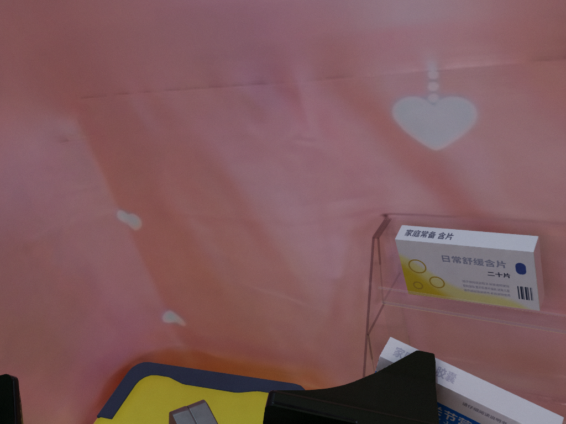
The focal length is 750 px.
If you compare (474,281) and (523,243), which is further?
(474,281)

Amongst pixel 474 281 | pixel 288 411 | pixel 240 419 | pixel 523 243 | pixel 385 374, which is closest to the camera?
pixel 288 411

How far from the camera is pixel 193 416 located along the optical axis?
45.5 cm

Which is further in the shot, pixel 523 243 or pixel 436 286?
pixel 436 286

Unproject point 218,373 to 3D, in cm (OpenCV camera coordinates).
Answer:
(-6.5, 16.4, 76.4)

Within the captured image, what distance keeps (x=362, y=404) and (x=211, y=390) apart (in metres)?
0.338

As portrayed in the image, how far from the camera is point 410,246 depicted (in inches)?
22.46

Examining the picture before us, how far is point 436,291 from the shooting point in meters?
0.590

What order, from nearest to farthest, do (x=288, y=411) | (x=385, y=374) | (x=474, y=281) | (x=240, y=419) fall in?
(x=288, y=411) < (x=385, y=374) < (x=474, y=281) < (x=240, y=419)

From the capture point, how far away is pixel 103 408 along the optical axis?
2.503 ft

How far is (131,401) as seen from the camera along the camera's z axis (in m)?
0.763

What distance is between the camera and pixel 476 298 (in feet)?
1.892

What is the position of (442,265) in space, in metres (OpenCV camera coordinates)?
(0.121, 0.041, 0.569)

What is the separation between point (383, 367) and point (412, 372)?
0.027 m

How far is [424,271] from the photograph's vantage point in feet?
1.908

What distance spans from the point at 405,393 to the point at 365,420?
40 mm

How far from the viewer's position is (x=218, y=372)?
0.765 meters

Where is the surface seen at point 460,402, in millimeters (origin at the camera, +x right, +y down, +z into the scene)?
(114, 122, 483)

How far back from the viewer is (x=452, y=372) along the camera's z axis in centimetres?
49.0

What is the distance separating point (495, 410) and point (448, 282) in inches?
5.03

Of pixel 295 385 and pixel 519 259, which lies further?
pixel 295 385

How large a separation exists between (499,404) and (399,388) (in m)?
0.069

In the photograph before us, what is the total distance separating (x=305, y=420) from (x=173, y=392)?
0.354m
